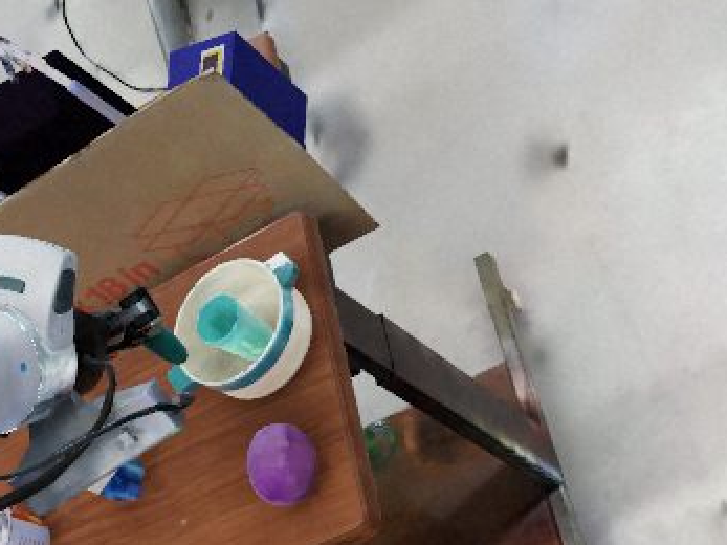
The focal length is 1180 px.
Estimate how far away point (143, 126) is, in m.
1.131
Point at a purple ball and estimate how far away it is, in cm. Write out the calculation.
Pixel: (277, 464)
Edge pixels: (282, 423), (282, 505)
Apparent size = 505 − 423 = 82 px
True size ≈ 6.9 cm
Distance = focal length × true size / apparent size = 1180 × 6.9 / 82 = 99.3 cm
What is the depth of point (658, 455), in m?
1.685
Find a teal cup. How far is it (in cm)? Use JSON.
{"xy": [218, 311], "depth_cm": 111.3}
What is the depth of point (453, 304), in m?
1.974
